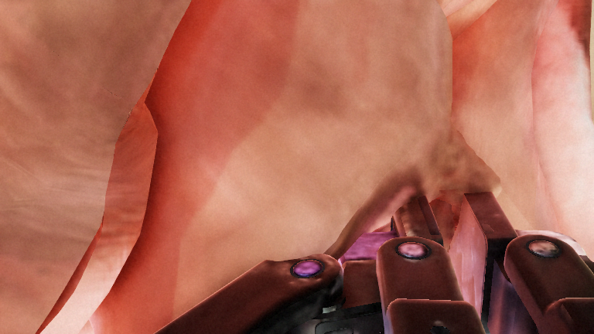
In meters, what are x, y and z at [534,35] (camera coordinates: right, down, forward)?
(0.062, -0.034, 0.187)

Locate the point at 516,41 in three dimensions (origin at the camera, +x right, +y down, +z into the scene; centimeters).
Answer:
(5.6, -3.2, 18.3)

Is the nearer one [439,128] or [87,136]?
[87,136]

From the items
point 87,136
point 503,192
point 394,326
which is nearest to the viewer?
point 394,326

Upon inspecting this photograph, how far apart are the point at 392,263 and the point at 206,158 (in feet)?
0.126

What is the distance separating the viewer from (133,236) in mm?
116

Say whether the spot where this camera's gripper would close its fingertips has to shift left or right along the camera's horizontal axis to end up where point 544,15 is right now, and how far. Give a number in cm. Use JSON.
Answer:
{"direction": "right", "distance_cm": 3.5}

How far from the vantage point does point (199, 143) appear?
5.10 inches

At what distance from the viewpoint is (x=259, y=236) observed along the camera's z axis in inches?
4.79

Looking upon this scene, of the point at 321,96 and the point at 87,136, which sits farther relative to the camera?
the point at 321,96

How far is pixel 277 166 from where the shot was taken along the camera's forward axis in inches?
5.03

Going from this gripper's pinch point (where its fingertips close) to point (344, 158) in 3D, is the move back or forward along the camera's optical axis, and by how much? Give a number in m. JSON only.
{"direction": "back", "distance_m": 0.038}

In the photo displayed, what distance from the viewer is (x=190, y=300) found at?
119 mm

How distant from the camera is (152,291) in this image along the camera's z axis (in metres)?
0.121

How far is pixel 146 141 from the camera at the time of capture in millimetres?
121

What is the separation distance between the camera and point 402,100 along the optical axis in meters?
0.135

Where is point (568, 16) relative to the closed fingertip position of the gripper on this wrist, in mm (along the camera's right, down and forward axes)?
(42, -49, 24)

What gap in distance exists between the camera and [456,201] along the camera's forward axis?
15.2cm

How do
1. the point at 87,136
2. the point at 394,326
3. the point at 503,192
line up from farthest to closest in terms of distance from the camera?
1. the point at 503,192
2. the point at 87,136
3. the point at 394,326

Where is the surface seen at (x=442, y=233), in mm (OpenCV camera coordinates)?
(31, 14, 153)

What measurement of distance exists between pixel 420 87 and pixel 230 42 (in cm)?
3.7

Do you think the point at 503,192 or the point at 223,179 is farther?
the point at 503,192

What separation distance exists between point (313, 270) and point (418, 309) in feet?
0.085

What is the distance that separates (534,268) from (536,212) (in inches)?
2.71

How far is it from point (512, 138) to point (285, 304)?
0.302 feet

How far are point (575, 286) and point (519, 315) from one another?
0.016 m

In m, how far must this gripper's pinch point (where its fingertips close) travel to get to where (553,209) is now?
0.041
